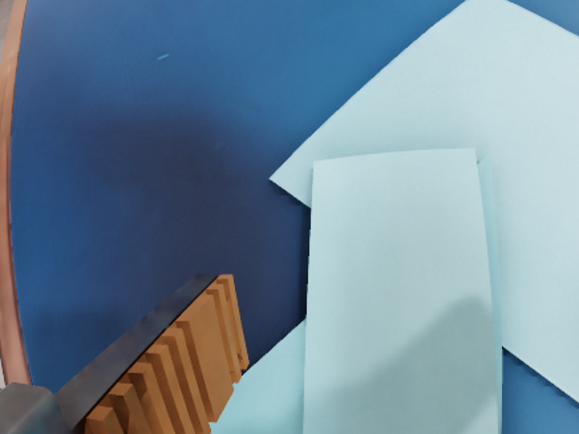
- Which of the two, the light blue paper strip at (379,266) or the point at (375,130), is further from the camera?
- the point at (375,130)
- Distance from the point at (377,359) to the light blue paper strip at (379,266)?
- roughly 20 mm
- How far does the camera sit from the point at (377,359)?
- roughly 85 mm
